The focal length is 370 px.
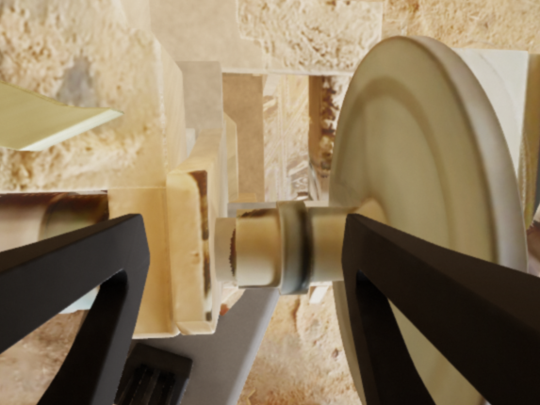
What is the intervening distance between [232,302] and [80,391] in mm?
719

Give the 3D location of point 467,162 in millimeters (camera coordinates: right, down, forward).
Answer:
(75, -15, 141)

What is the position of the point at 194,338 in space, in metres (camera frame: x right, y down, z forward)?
(-0.198, 0.357, 0.965)

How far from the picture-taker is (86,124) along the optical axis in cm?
18.4

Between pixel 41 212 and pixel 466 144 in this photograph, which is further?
pixel 41 212

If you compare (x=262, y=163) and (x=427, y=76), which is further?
(x=262, y=163)

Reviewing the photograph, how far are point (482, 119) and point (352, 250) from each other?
96 mm

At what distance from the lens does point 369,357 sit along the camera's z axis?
70 millimetres

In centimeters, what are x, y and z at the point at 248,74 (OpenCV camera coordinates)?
(-4.4, -25.7, 74.8)

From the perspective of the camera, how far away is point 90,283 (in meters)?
0.063

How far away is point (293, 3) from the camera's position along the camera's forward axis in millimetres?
392

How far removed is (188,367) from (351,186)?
796mm

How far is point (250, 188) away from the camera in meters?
0.575

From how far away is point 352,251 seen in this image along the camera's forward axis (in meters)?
0.081

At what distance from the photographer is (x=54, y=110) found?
0.176 meters

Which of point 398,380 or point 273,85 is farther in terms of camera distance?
point 273,85

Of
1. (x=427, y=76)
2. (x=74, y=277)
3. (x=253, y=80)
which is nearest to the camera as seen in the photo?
(x=74, y=277)

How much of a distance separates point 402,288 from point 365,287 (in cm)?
2.5

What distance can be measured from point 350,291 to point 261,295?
0.906 metres

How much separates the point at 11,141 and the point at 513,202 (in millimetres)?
216

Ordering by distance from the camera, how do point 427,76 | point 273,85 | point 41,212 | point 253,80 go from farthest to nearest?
point 273,85 → point 253,80 → point 41,212 → point 427,76

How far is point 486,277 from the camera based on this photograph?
42 millimetres

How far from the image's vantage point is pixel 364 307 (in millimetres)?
76
